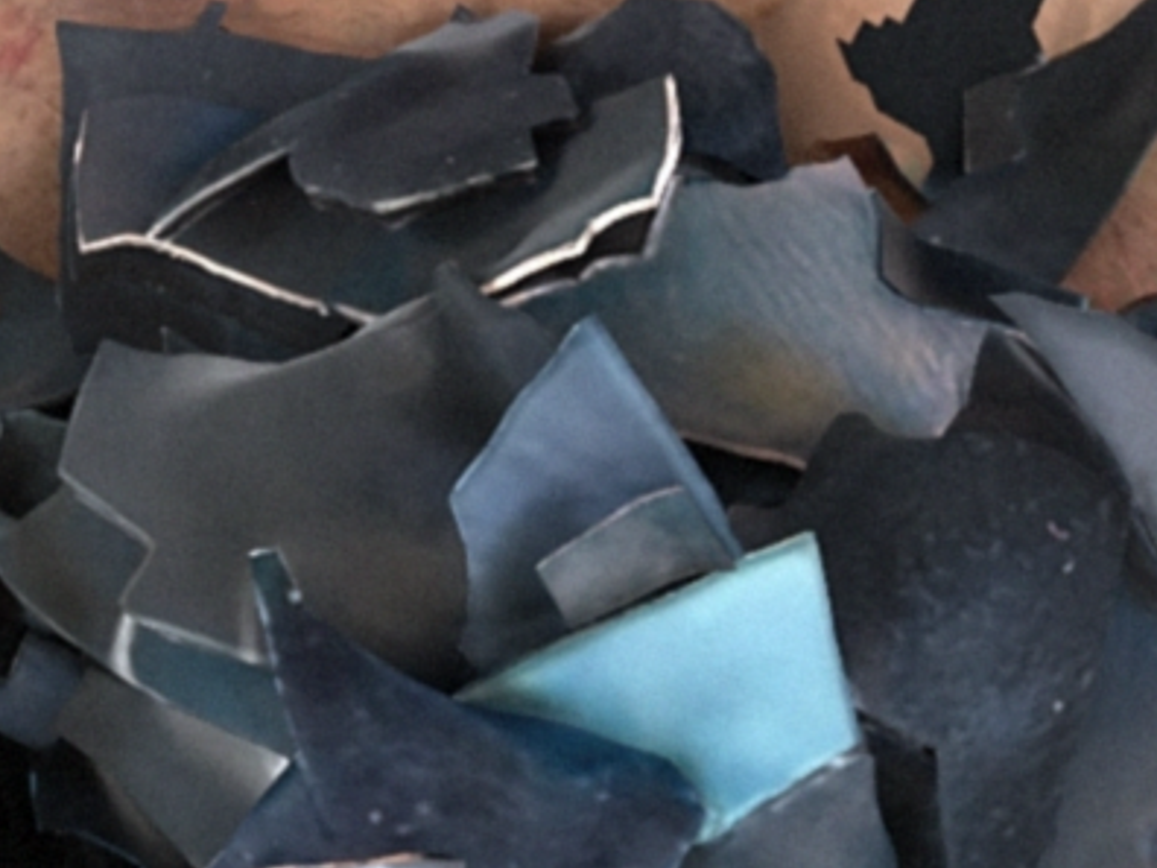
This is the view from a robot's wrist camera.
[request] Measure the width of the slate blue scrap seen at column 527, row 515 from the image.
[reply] The estimated width of the slate blue scrap seen at column 527, row 515 is 2.5 cm.
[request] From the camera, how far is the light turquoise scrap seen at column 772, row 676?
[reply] Judging by eye, the light turquoise scrap seen at column 772, row 676 is 9.5 cm from the camera.
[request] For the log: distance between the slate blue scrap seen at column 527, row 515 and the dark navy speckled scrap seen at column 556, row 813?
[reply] As the crow flies, the slate blue scrap seen at column 527, row 515 to the dark navy speckled scrap seen at column 556, row 813 is 3.1 cm.
